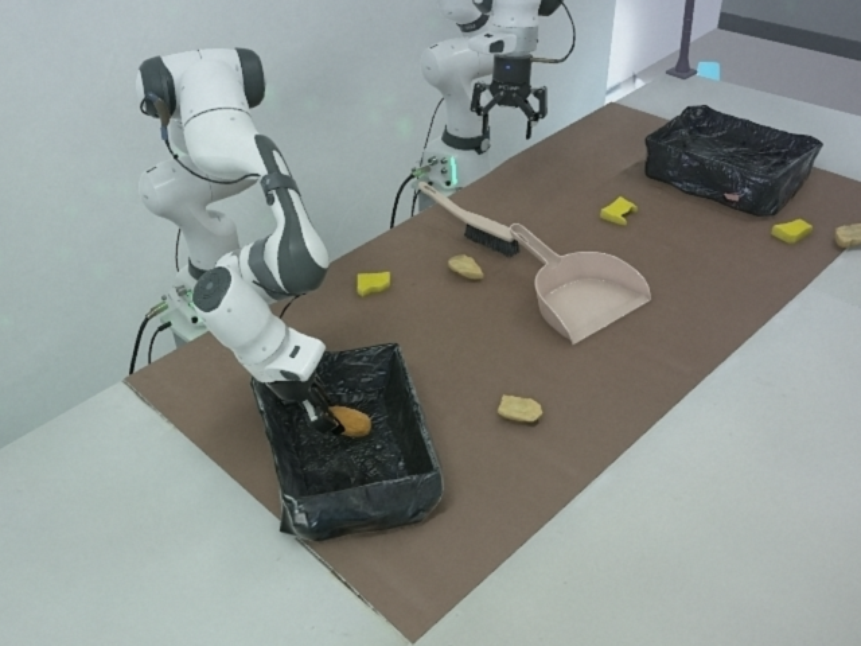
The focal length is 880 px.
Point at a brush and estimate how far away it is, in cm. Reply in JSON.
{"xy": [497, 241], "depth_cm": 194.4}
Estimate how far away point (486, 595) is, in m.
1.265
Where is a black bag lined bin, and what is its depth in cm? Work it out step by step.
Position in the image: (712, 167)
Edges: (647, 135), (805, 182)
Span in the image = sqrt((805 - 647)^2 + (182 - 135)^2) = 165 px
Real span: about 36.8 cm
Depth = focal length * real span / span in the image = 880 * 36.8 / 165 = 196.3 cm
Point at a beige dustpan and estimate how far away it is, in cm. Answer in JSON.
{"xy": [599, 287], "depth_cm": 180.8}
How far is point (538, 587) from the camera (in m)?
1.269
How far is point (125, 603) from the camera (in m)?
1.299
